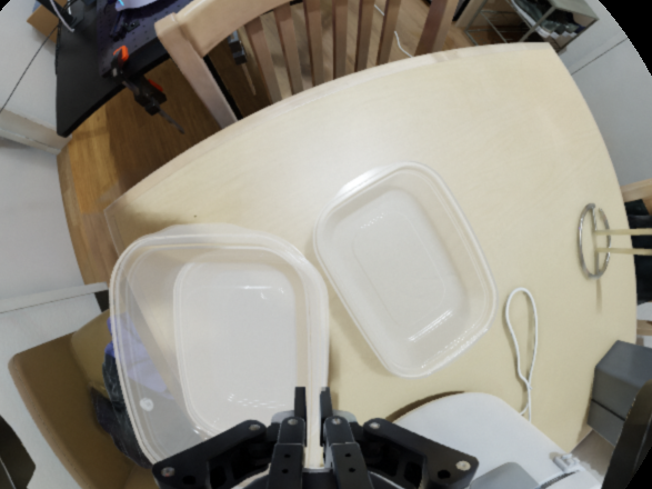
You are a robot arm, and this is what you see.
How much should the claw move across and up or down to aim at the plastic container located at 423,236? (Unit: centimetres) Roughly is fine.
13 right, then 11 up
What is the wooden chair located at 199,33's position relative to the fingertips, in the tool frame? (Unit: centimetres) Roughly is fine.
13 left, then 36 up, then 8 forward
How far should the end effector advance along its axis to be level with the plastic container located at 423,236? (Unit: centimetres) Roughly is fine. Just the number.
13
